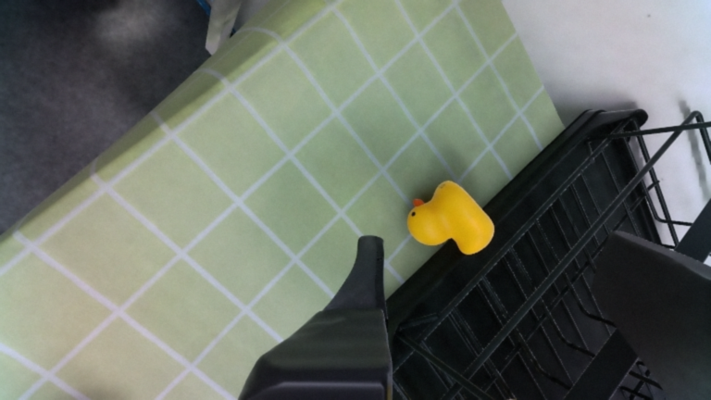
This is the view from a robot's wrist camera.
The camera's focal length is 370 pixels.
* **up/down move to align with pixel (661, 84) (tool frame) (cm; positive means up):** 3.3
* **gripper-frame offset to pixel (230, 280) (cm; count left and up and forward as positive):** (11.1, -5.6, 6.7)
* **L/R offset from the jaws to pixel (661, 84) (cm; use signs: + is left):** -18.5
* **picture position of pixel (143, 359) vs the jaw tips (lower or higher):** lower
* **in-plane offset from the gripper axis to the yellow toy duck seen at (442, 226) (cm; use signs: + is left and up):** (-1.2, -4.0)
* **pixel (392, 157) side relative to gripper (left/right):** left
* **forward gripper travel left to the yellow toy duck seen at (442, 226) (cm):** 9.7
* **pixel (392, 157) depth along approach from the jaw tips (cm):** 13.0
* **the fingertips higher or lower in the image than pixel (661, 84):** lower
